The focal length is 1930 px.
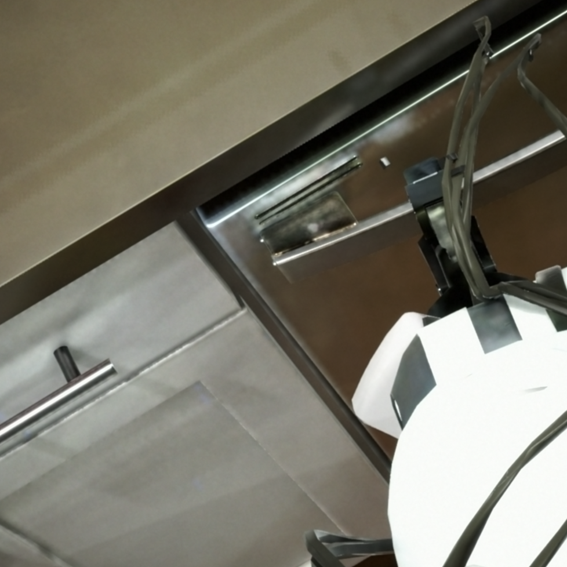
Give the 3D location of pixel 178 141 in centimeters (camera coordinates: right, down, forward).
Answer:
(-6.0, -8.1, 110.3)

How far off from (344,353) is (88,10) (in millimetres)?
360

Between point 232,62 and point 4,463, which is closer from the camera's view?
point 232,62

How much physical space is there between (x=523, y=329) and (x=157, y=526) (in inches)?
27.87

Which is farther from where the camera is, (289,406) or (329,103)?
(289,406)

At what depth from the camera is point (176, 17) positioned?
113.3cm

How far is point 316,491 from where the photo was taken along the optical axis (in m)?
1.61

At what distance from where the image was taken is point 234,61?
43.79 inches

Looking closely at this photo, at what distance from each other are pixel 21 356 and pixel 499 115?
1.091 ft

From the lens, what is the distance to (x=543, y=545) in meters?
0.55

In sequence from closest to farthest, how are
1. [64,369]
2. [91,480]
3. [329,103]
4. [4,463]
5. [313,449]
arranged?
[329,103]
[64,369]
[4,463]
[91,480]
[313,449]

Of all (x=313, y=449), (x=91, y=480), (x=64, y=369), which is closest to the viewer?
(x=64, y=369)

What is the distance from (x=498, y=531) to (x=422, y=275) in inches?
31.20

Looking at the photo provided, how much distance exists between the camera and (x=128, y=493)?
57.41 inches

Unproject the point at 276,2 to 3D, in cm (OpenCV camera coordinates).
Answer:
(-0.4, -16.3, 111.9)

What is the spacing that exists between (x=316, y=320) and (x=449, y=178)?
42.1 cm

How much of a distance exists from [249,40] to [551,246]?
0.38 meters

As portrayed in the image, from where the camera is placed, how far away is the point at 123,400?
4.299ft

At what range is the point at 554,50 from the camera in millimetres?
1171

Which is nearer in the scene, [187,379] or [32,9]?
[32,9]

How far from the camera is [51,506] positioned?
1.41 meters

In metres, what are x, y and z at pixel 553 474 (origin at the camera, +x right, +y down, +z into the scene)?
(0.078, 0.055, 0.559)

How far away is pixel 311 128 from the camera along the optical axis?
1117mm
